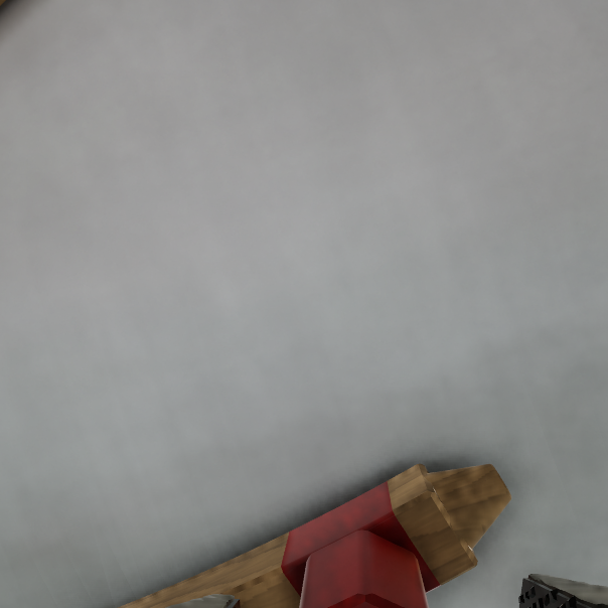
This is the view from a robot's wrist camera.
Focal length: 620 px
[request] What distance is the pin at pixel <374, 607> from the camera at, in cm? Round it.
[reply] 7 cm
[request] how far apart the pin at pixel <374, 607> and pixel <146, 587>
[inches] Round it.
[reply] 3 in
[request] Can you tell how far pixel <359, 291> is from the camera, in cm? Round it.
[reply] 11 cm
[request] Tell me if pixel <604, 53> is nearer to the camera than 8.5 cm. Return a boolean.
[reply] False
